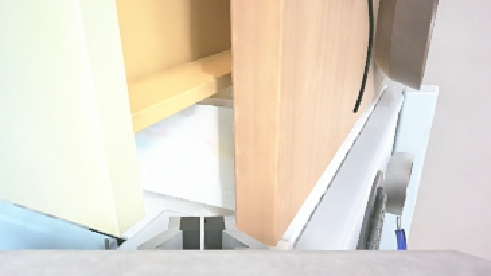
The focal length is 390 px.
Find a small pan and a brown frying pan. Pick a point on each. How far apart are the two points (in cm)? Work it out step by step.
Small pan: at (394, 191), depth ~ 58.4 cm
Brown frying pan: at (413, 6), depth ~ 42.0 cm
Offset in the image plane ~ 21.8 cm
Depth offset = 58.4 - 42.0 = 16.4 cm
Distance = sqrt(offset in the image plane**2 + depth offset**2) = sqrt(21.8**2 + 16.4**2) = 27.3 cm
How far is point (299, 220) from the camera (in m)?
0.306
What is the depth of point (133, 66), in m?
0.262
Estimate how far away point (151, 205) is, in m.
0.341
